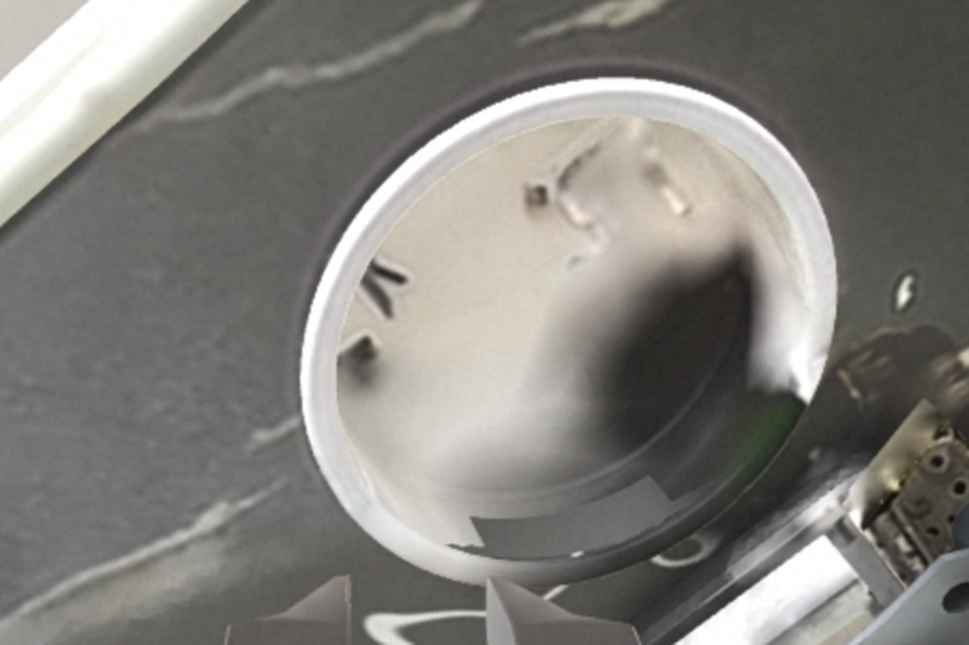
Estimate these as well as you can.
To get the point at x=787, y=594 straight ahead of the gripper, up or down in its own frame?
down

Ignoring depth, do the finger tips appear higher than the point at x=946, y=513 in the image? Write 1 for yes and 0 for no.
0

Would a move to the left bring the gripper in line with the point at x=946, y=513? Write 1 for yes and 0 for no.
0

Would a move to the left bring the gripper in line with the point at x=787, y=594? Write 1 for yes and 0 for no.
0

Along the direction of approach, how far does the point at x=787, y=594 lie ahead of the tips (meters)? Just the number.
0.058

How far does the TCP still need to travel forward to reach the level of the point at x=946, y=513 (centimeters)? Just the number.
5.9

